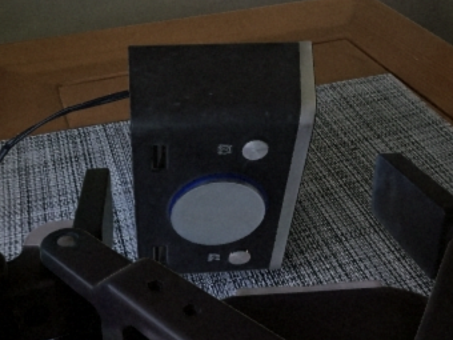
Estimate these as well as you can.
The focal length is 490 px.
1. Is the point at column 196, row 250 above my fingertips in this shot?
No.
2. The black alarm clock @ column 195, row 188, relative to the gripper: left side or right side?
For the black alarm clock @ column 195, row 188, it's left.
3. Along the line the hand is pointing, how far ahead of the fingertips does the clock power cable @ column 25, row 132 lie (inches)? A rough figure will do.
About 3 in along the axis.
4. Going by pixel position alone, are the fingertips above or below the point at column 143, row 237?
In the shot, the fingertips are above the point at column 143, row 237.
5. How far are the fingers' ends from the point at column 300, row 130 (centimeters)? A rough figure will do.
Around 3 cm to the point at column 300, row 130.
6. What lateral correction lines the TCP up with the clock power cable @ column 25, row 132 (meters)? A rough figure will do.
Best guess: 0.09 m left.
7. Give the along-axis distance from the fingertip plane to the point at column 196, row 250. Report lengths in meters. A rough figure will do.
Close to 0.03 m.
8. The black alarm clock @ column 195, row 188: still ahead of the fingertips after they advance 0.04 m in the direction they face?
No.
